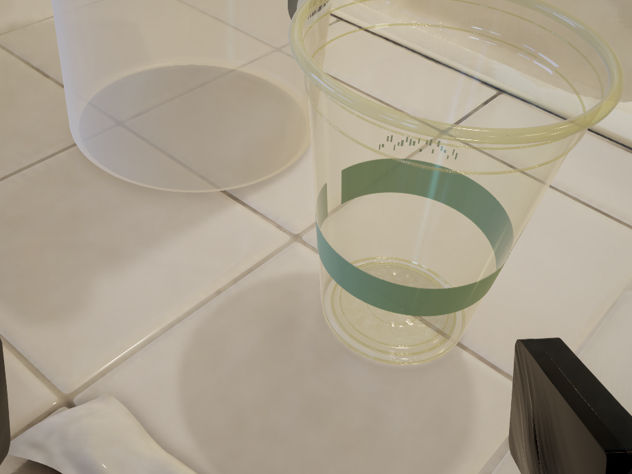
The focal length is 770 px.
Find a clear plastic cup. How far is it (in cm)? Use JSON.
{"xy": [455, 111], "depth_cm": 26.8}
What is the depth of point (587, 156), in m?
0.372
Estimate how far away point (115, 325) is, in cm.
27.0
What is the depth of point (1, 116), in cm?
36.3
